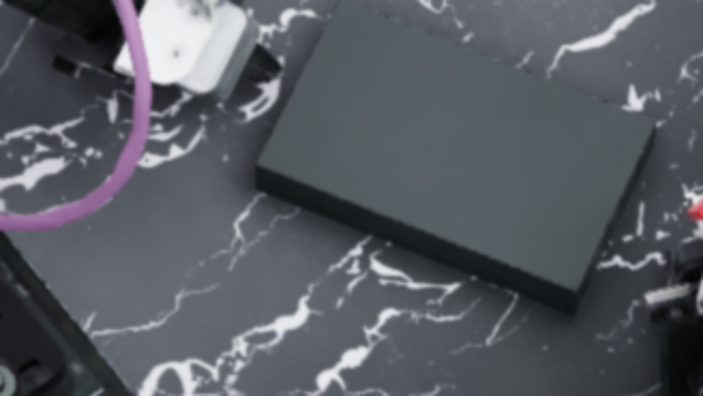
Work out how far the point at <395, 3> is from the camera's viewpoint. About 246 cm
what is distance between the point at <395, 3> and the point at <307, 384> About 20 cm
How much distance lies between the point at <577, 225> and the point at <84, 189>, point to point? About 23 cm
